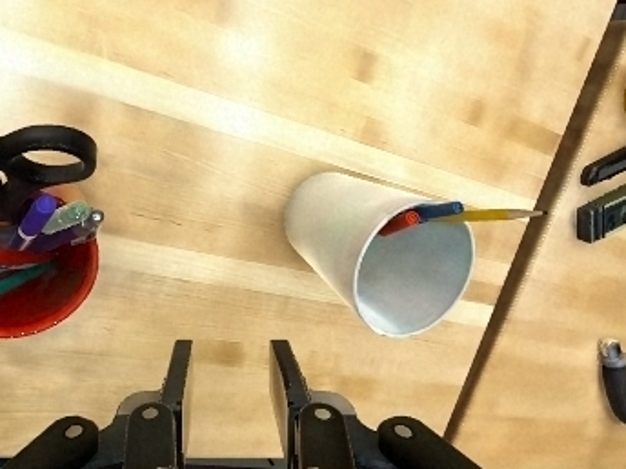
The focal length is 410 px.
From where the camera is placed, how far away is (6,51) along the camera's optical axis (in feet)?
0.72

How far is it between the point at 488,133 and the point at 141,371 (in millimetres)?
413

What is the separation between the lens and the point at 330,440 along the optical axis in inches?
4.40

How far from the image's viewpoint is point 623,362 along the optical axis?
2.315 ft

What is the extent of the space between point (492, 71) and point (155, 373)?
0.43 meters

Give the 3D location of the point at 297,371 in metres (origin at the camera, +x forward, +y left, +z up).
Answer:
(0.141, 0.008, -0.041)

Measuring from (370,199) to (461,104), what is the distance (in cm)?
19.8

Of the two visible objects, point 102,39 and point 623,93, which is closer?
point 102,39

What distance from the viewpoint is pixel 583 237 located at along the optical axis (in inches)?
22.96

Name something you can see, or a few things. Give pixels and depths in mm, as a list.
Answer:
- black scissors [4,199]: 169 mm
- white cup [344,217]: 304 mm

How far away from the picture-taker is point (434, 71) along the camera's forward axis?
1.322 feet

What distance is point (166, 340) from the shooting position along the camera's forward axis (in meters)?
0.36

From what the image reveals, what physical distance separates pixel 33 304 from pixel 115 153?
117 mm

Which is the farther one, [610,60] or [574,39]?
[610,60]

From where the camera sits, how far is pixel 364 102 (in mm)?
377

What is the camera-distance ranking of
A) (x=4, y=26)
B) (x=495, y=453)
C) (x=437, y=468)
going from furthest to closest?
(x=495, y=453)
(x=4, y=26)
(x=437, y=468)

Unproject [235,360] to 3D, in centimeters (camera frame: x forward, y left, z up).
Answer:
(40.9, 7.9, -11.4)

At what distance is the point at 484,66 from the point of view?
431 mm
